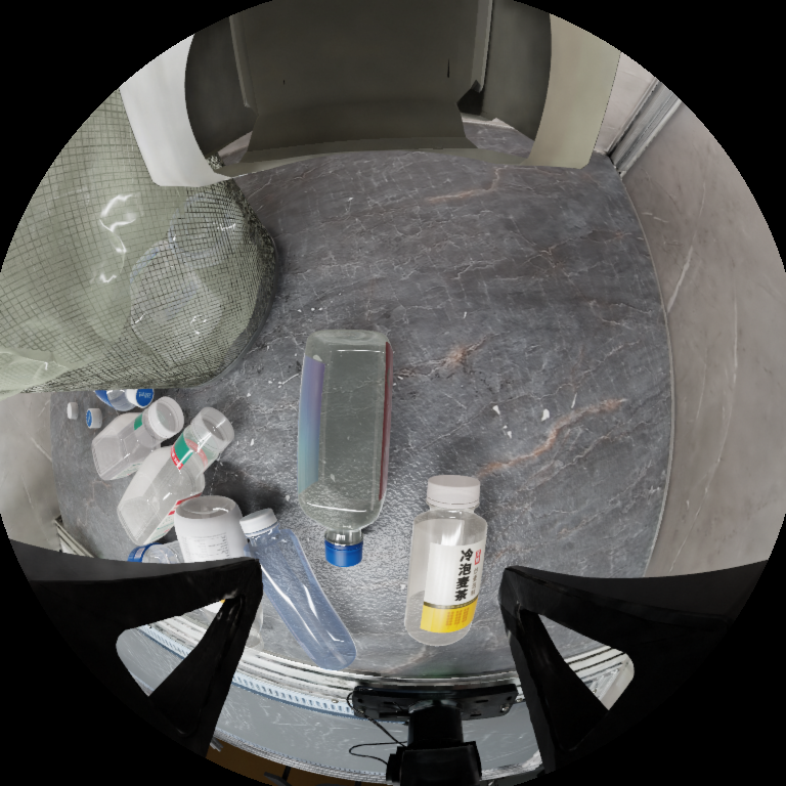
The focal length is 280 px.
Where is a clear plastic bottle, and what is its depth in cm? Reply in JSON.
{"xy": [340, 382], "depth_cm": 17.9}
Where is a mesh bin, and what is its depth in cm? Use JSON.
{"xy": [270, 286], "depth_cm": 23.7}
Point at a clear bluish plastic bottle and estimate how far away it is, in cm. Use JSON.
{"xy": [289, 565], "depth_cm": 19.4}
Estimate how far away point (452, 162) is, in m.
0.247
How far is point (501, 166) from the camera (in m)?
0.242
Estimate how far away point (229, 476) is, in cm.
24.5
